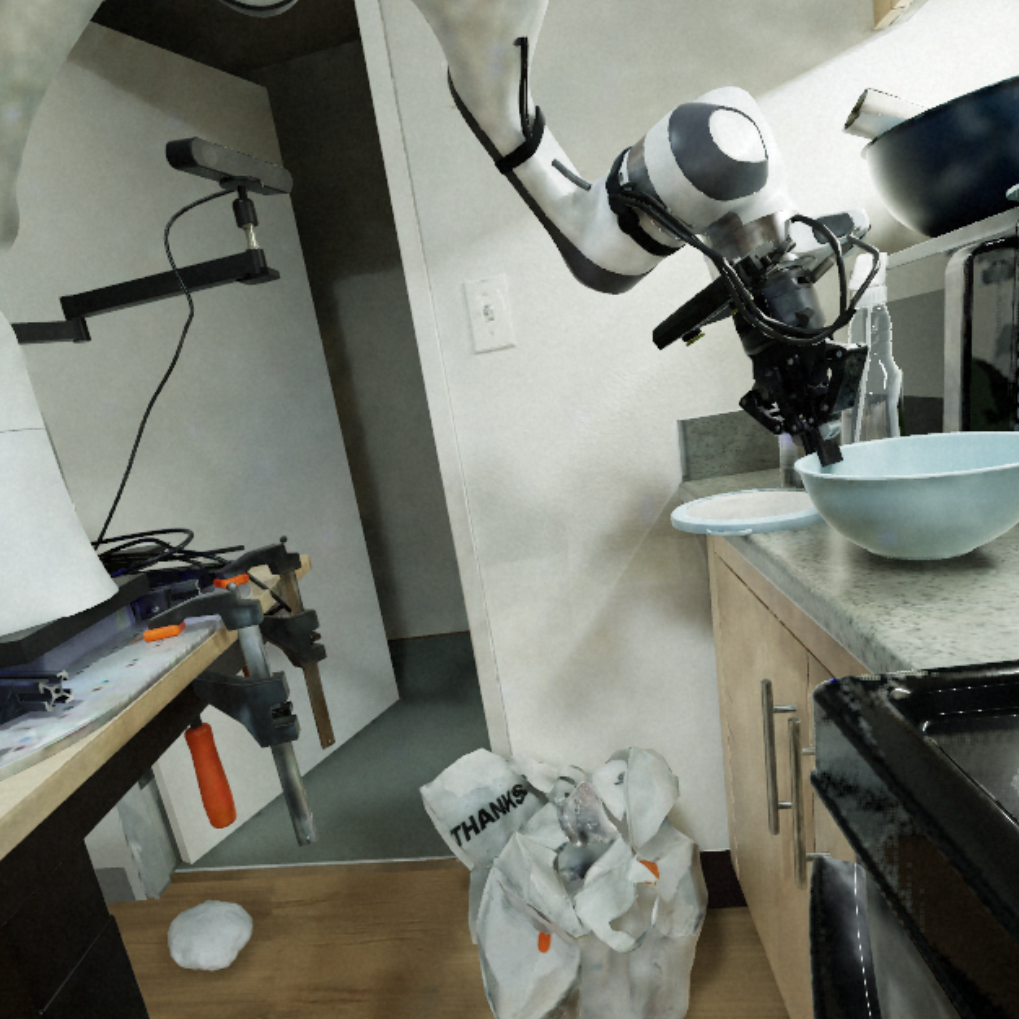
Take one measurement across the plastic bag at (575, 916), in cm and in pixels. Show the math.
Physical size: about 38.1 cm
Endpoints: (478, 946), (704, 879)
Size in the image = sqrt((704 - 478)^2 + (946 - 879)^2) = 236 px
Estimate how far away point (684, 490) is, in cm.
106.2
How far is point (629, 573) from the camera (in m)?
1.162
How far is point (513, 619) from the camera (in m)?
1.214
